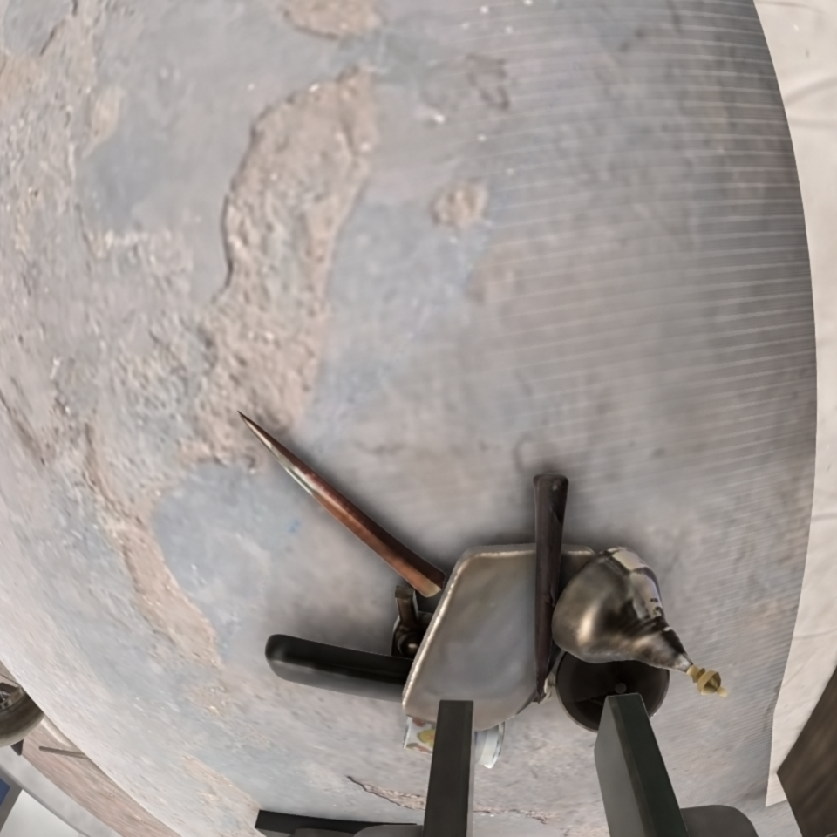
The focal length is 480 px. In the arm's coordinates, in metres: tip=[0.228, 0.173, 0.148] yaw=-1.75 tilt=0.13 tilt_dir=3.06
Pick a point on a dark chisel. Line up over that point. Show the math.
Dark chisel: at (548, 525)
Spot straight below the gripper: (511, 479)
Error right in the picture ≈ 0.013 m
Error up in the picture ≈ -0.010 m
Picture right, in the arm's axes = (cos(yaw), sin(yaw)) = (cos(-1.75), sin(-1.75)) = (-0.178, -0.984)
Picture up, in the arm's axes = (-sin(yaw), cos(yaw)) = (0.984, -0.178)
Move = error right × picture right + error up × picture up = 0.013 × (-0.178, -0.984) + (-0.010) × (0.984, -0.178) = (-0.012, -0.011) m
Target = tip + move = (0.228, 0.173) + (-0.012, -0.011) = (0.216, 0.162) m
Distance to move = √((-0.012)² + (-0.011)²) = 0.016 m
Already lined up (within 0.02 m)? 0.016 < 0.02, so yes
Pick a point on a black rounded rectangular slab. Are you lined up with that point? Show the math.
Black rounded rectangular slab: at (323, 658)
Spot straight below the gripper: (511, 479)
Error right in the picture ≈ -0.081 m
Error up in the picture ≈ -0.075 m
Picture right, in the arm's axes = (cos(yaw), sin(yaw)) = (cos(-1.75), sin(-1.75)) = (-0.178, -0.984)
Picture up, in the arm's axes = (-sin(yaw), cos(yaw)) = (0.984, -0.178)
Move = error right × picture right + error up × picture up = -0.081 × (-0.178, -0.984) + (-0.075) × (0.984, -0.178) = (-0.059, 0.093) m
Target = tip + move = (0.228, 0.173) + (-0.059, 0.093) = (0.169, 0.266) m
Distance to move = √((-0.059)² + 0.093²) = 0.110 m
Lined up (within 0.02 m)? 0.110 ≥ 0.02, so no
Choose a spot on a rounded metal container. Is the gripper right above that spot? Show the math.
Rounded metal container: at (602, 622)
Spot straight below the gripper: (511, 479)
Error right in the picture ≈ 0.033 m
Error up in the picture ≈ -0.042 m
Picture right, in the arm's axes = (cos(yaw), sin(yaw)) = (cos(-1.75), sin(-1.75)) = (-0.178, -0.984)
Picture up, in the arm's axes = (-sin(yaw), cos(yaw)) = (0.984, -0.178)
Move = error right × picture right + error up × picture up = 0.033 × (-0.178, -0.984) + (-0.042) × (0.984, -0.178) = (-0.047, -0.025) m
Target = tip + move = (0.228, 0.173) + (-0.047, -0.025) = (0.181, 0.148) m
Distance to move = √((-0.047)² + (-0.025)²) = 0.053 m
Lined up (within 0.02 m)? 0.053 ≥ 0.02, so no
